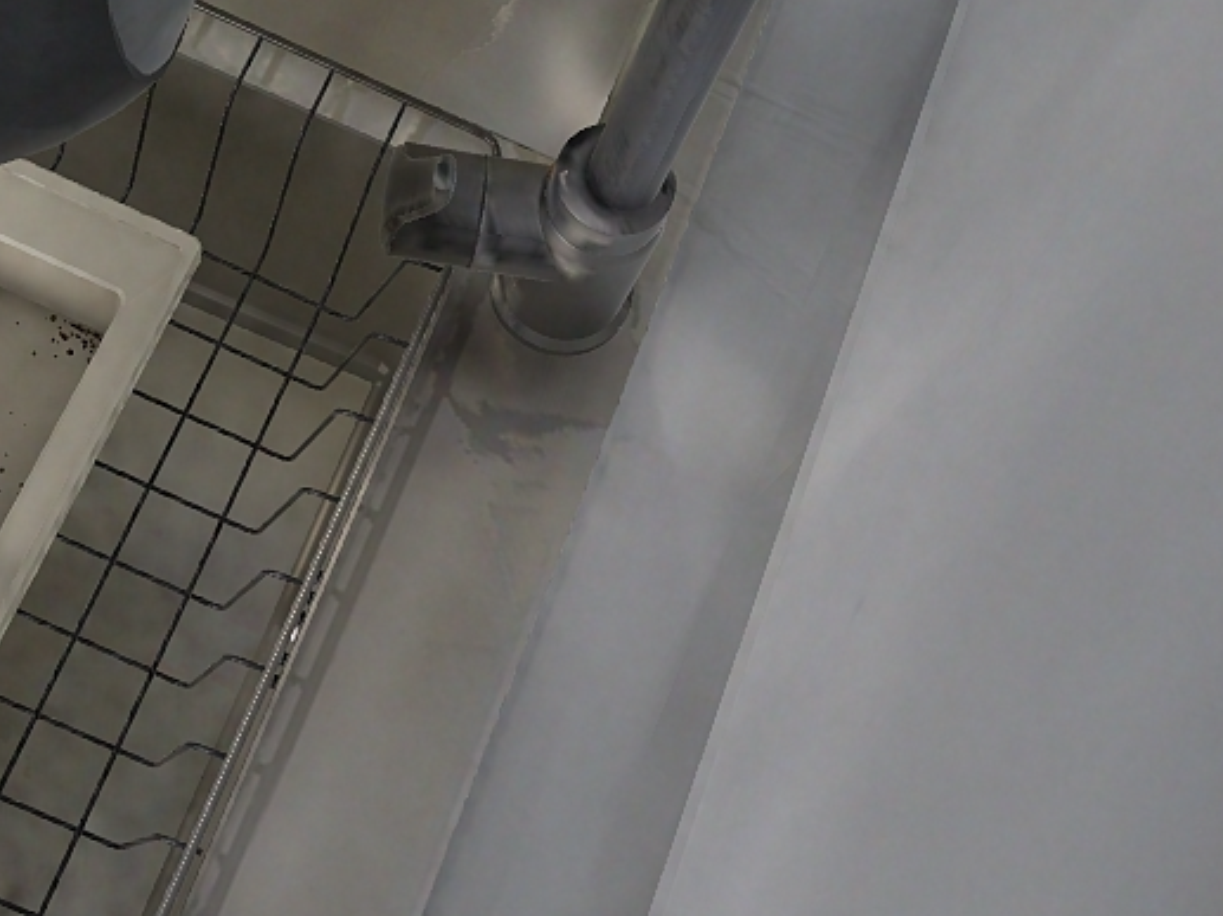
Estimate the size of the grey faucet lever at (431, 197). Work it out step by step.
True size ~ 3.6 cm
Edge pixels: (422, 260), (440, 146)
Size in pixels = sqrt((440 - 422)**2 + (260 - 146)**2) = 115 px
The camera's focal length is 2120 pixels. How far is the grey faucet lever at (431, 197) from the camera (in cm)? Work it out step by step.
Depth = focal length * true size / size in pixels = 2120 * 3.6 / 115 = 66.4 cm
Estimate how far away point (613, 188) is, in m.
0.64
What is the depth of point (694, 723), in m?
0.70
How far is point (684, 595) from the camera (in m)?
0.71
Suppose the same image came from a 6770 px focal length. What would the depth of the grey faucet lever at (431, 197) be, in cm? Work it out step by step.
Depth = focal length * true size / size in pixels = 6770 * 3.6 / 115 = 211.9 cm
